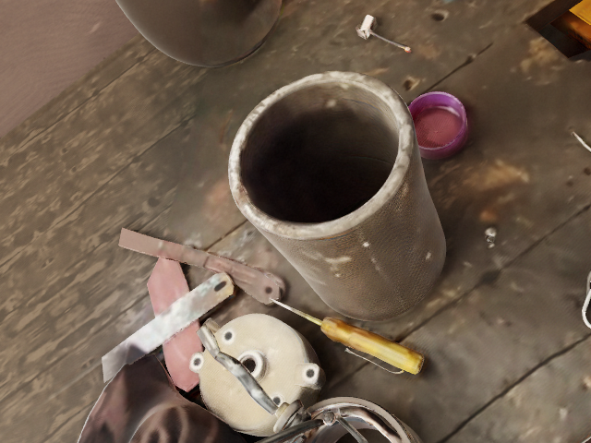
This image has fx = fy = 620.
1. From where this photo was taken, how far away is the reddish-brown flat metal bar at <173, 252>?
Approximately 0.543 meters.
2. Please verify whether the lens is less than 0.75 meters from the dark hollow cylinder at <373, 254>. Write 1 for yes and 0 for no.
1
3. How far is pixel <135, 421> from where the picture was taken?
Approximately 0.435 meters.
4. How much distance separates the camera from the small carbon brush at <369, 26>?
Approximately 0.571 meters.
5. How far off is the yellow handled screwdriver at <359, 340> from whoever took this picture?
Approximately 0.445 meters.
